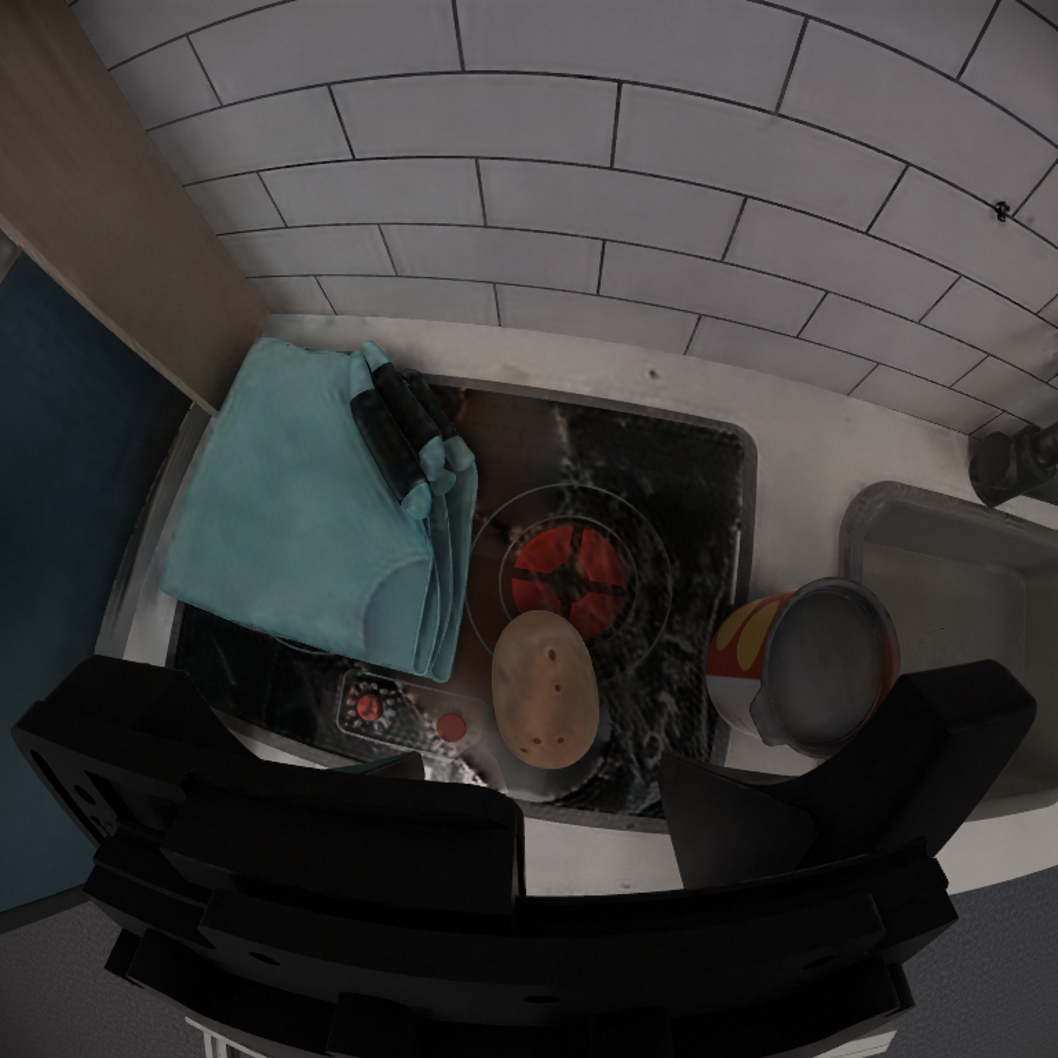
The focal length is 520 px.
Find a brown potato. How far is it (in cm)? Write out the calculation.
Location: (535, 663)
Edges: (545, 610), (545, 768)
Apparent size = 768 - 610 = 158 px
True size ~ 6.1 cm
Distance from the camera = focal length * true size / apparent size = 520 * 6.1 / 158 = 20.1 cm
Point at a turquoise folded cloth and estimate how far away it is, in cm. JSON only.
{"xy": [287, 521], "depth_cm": 21.8}
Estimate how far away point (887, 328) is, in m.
0.19
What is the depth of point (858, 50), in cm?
7.9
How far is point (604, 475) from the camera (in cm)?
23.5
